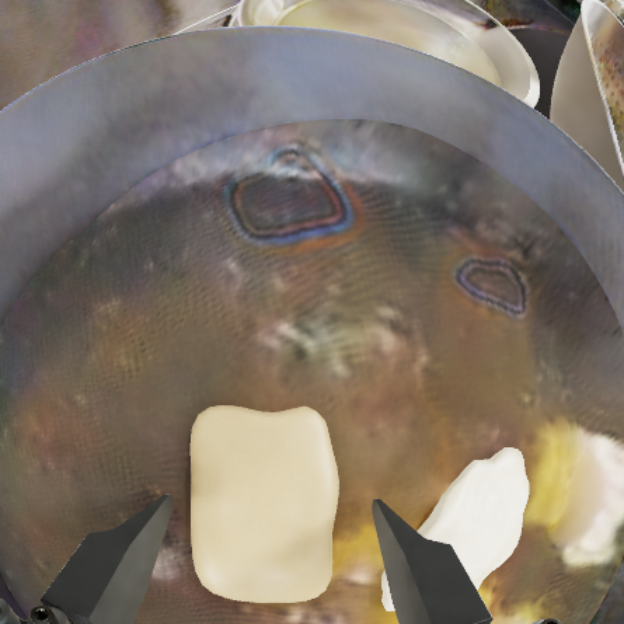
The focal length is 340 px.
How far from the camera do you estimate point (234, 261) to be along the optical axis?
0.127 m

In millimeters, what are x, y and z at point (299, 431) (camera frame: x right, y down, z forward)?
(-4, 40, 110)

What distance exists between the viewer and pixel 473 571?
0.097 metres

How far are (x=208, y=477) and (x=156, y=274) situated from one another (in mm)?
78

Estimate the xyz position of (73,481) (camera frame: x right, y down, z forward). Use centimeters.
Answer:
(-9.0, 7.0, 10.0)

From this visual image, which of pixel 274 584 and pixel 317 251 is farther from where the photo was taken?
pixel 317 251

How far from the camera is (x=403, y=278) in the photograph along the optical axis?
131mm

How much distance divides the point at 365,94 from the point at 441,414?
0.133m

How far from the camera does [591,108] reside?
0.499 feet

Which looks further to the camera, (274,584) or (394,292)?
(394,292)

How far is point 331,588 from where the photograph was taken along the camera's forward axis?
100 millimetres

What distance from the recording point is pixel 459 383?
122 millimetres

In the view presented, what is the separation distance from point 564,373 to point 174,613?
0.619 feet

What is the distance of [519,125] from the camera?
11.3 cm

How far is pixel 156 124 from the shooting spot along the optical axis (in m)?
0.121

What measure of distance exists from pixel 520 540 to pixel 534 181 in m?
0.155
